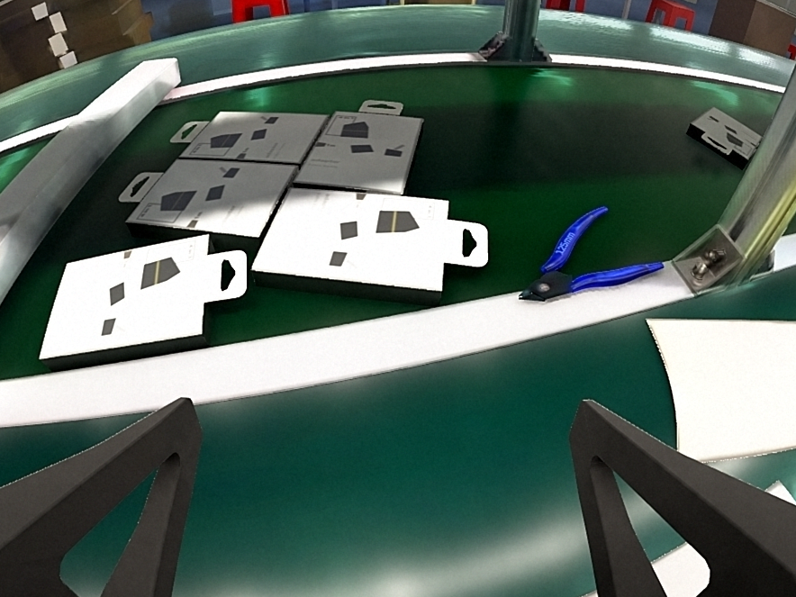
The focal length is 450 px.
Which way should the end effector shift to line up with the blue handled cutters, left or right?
right

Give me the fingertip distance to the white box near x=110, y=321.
approximately 10.0in

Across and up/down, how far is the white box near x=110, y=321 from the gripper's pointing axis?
left 7.6in, then down 2.7in

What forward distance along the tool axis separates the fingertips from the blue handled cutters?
approximately 7.4in

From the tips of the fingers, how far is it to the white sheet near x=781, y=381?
approximately 13.3in

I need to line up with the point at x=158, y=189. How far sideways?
left 8.2in

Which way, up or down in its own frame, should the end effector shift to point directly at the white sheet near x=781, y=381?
down

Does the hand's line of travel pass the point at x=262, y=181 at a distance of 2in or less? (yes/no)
no

